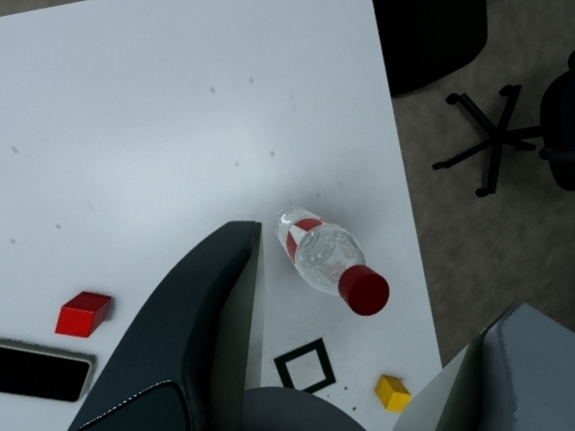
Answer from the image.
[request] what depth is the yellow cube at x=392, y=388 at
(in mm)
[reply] 429
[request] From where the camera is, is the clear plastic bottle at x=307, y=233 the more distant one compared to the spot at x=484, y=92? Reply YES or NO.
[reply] NO
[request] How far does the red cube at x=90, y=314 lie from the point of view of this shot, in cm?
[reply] 28.0
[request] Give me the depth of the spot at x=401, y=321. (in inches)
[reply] 17.6
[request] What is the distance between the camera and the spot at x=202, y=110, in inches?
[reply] 11.9
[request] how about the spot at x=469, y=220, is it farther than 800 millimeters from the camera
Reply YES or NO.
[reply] YES
